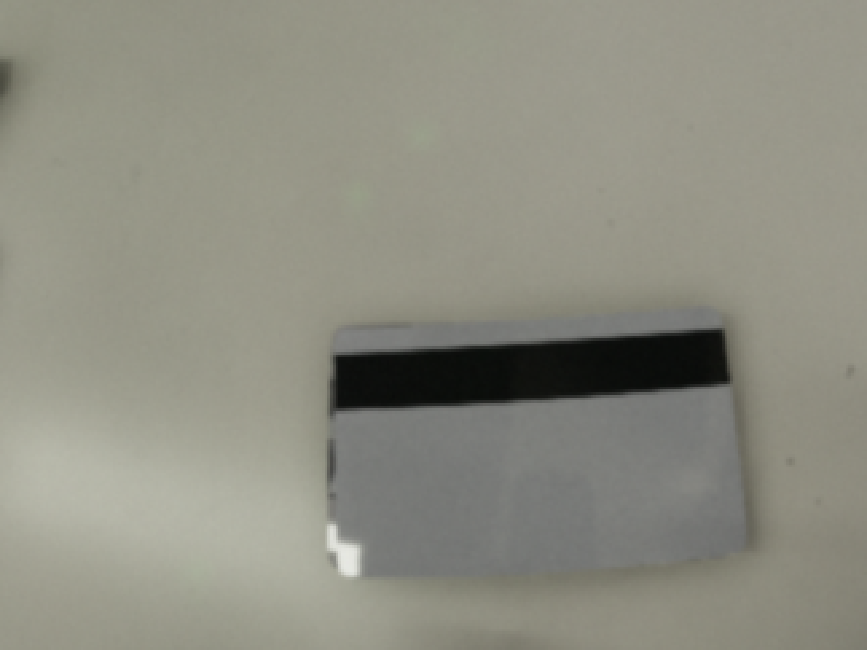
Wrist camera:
Where along the depth axis is the grey plastic card located at x=581, y=441, counting from the camera, in cm? Answer: 14.6 cm.
Length of the grey plastic card located at x=581, y=441 (longest side), in cm? Answer: 8.5 cm.
Let me know whether the grey plastic card located at x=581, y=441 exceeds 9.9 cm in width. Reply YES or NO. Answer: NO.
